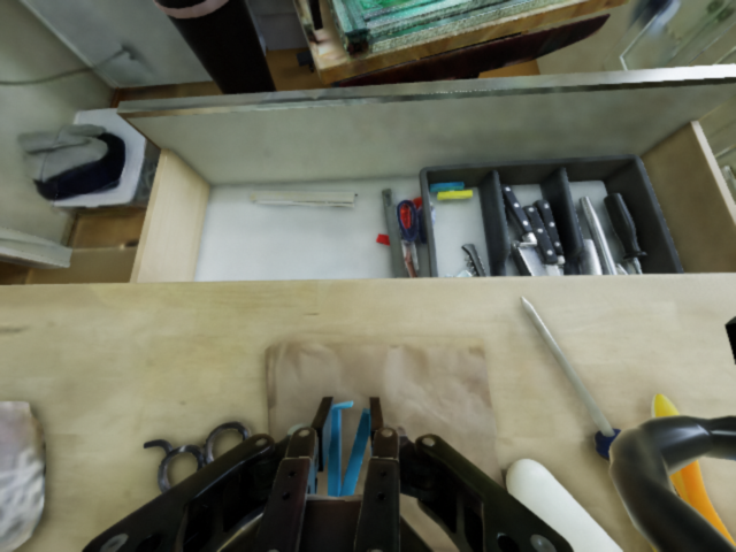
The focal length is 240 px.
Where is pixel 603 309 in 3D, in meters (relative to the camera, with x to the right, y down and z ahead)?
(0.184, 0.027, 0.187)

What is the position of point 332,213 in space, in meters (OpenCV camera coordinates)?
(-0.064, -0.114, 0.433)

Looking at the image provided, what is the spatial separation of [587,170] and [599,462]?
1.411 ft

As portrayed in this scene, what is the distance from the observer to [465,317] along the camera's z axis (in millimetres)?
189

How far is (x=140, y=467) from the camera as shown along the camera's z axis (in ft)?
0.57

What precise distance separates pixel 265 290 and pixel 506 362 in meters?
0.20

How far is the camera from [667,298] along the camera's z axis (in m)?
0.19

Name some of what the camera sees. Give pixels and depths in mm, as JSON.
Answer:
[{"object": "silver utensil", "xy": [597, 232], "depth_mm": 367}, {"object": "screwdriver", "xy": [600, 436], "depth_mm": 157}, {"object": "blue clip", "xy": [355, 455], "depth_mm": 143}]

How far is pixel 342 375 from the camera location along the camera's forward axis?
18.1 centimetres

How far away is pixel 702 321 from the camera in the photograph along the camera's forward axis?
0.596 feet

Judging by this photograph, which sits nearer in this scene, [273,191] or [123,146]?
[273,191]

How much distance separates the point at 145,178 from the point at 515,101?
5.596ft

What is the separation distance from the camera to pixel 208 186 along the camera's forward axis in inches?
17.95

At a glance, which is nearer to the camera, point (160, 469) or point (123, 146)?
point (160, 469)

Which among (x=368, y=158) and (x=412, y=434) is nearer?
(x=412, y=434)

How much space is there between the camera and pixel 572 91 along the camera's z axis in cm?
29.5

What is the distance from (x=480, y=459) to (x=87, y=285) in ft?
1.14

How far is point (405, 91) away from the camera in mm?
299
